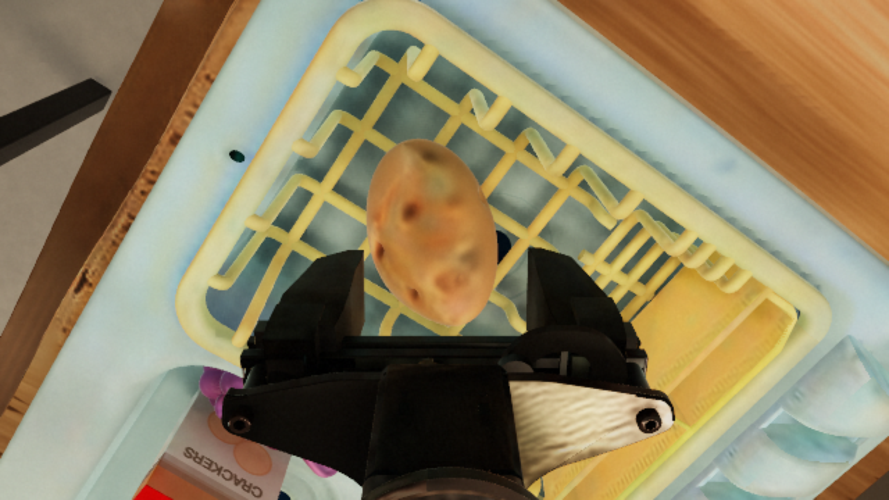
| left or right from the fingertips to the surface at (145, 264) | left |
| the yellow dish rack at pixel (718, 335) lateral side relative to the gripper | right |
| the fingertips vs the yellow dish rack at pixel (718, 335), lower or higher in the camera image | higher |
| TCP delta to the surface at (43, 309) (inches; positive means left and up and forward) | [8, -3, 4] |
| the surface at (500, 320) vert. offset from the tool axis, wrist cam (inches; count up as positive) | -2 |
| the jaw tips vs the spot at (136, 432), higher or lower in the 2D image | higher |
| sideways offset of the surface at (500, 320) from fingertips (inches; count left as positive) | -1 |
